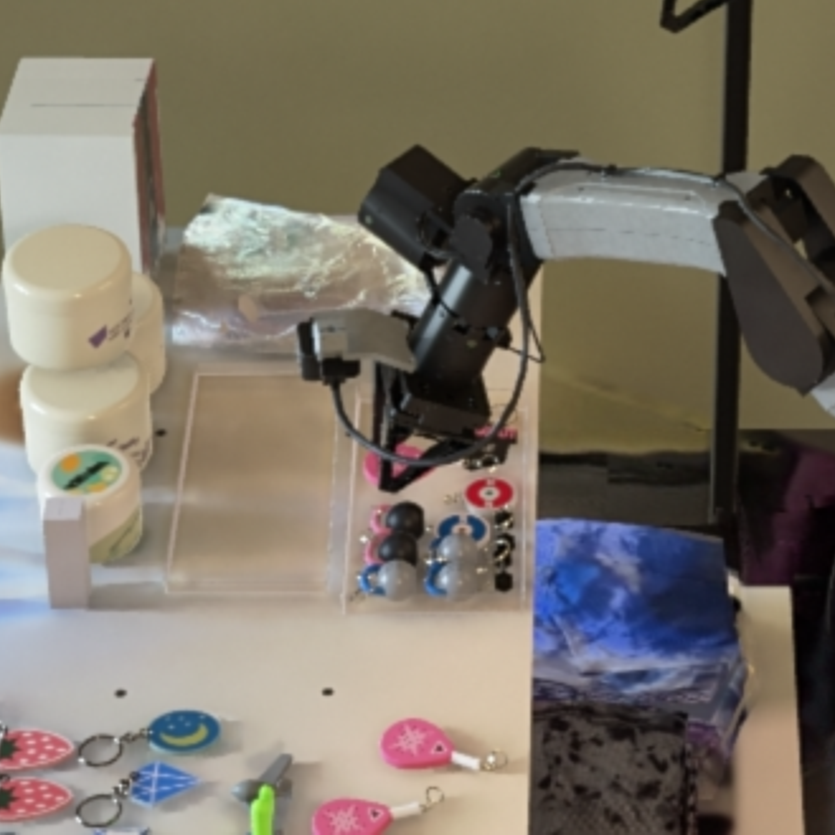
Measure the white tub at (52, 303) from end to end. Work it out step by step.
True span: about 10.6 cm
Edges: (64, 226), (73, 370)
Span in the image = sqrt((73 - 64)^2 + (370 - 226)^2) = 144 px
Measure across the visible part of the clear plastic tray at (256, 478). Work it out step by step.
True span: about 11.3 cm
Edges: (178, 473), (334, 483)
Span in the image = sqrt((334 - 178)^2 + (483 - 473)^2) = 156 px
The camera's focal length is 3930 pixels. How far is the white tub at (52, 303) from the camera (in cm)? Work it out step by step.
Depth = focal length * true span / span in the image = 3930 * 10.6 / 144 = 289.3 cm
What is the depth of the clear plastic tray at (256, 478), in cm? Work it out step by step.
Depth = focal length * true span / span in the image = 3930 * 11.3 / 156 = 284.7 cm
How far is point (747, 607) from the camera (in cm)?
331.1
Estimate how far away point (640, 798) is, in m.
2.955
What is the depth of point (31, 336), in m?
2.806
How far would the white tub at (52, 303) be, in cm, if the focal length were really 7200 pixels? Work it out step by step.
Depth = focal length * true span / span in the image = 7200 * 10.6 / 144 = 530.0 cm
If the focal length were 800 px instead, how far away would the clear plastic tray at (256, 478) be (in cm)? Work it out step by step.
Depth = focal length * true span / span in the image = 800 * 11.3 / 156 = 57.9 cm
